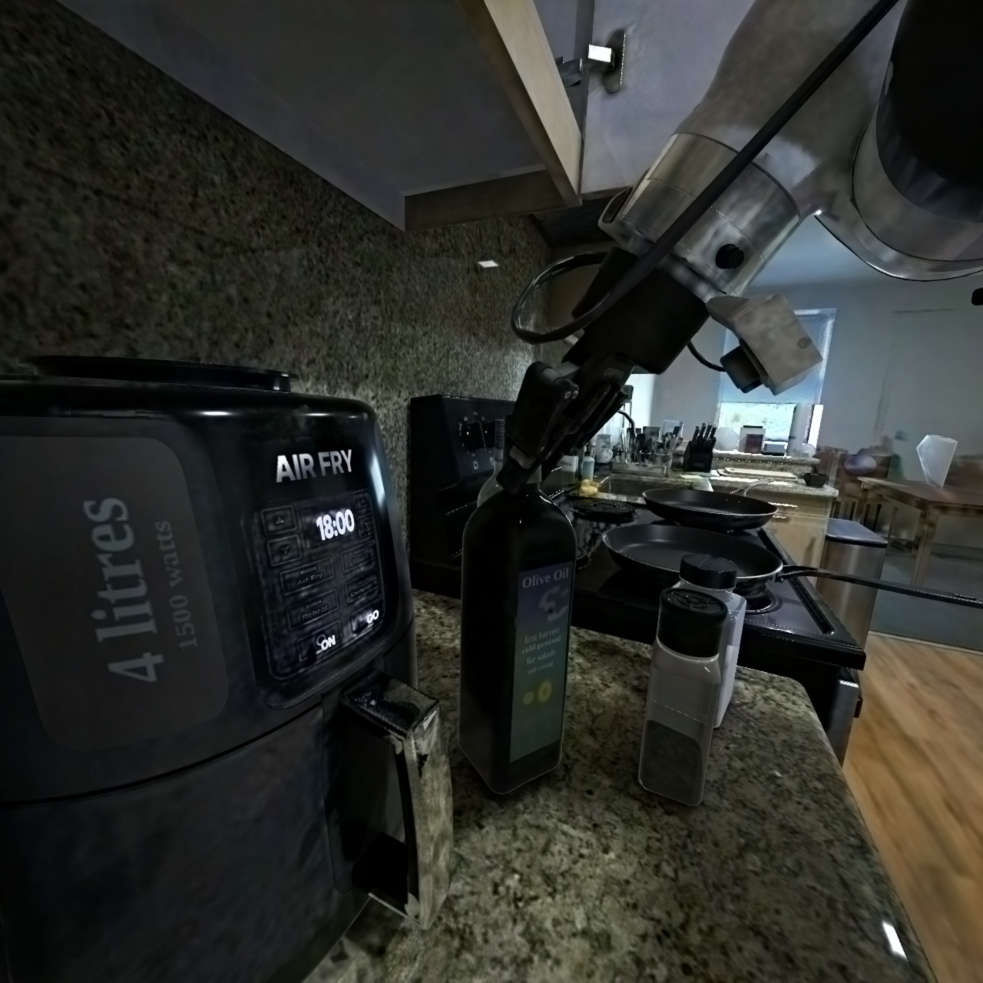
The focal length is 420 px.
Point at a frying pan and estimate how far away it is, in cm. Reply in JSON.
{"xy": [671, 508], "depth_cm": 101.6}
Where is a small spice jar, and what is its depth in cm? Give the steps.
Pixel: (683, 654)
Endpoints: (670, 798), (695, 590)
Span in pixels = √((695 − 670)² + (798 − 590)²) = 209 px
Real span ≈ 17.7 cm
Distance = focal length × real span ÷ span in pixels = 420 × 17.7 ÷ 209 = 35.6 cm
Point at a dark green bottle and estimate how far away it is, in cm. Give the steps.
Pixel: (504, 750)
Endpoints: (512, 790), (521, 490)
Span in pixels = √((521 − 512)² + (790 − 490)²) = 300 px
Real span ≈ 24.5 cm
Distance = focal length × real span ÷ span in pixels = 420 × 24.5 ÷ 300 = 34.3 cm
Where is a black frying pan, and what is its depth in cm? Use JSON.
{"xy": [653, 541], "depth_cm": 83.7}
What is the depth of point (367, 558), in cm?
24.4
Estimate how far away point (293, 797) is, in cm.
20.6
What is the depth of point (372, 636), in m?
0.246
